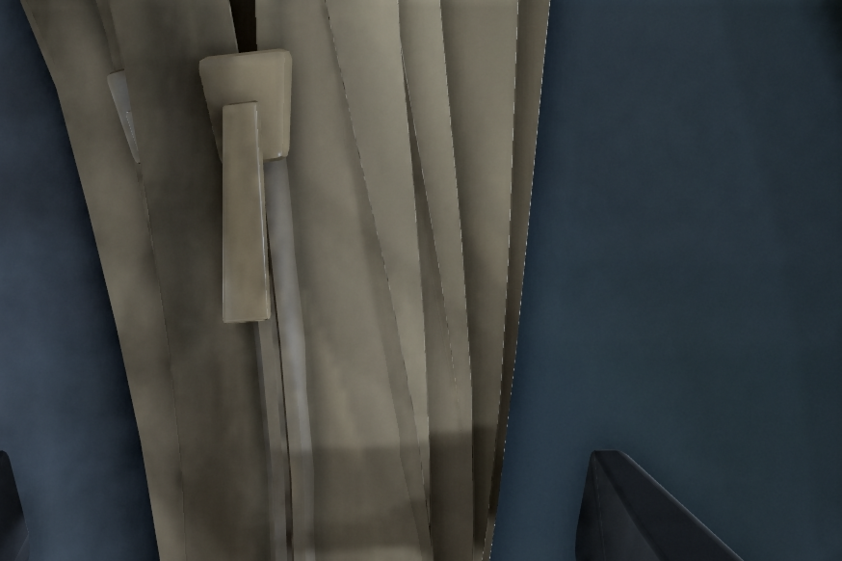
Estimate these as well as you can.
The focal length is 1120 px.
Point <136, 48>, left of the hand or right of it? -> Left
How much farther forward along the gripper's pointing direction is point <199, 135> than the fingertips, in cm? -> Approx. 1.0 centimetres
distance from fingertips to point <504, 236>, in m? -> Approx. 0.033 metres
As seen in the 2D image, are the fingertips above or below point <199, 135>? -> Below
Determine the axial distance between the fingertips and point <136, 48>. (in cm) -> Approx. 1.5 centimetres
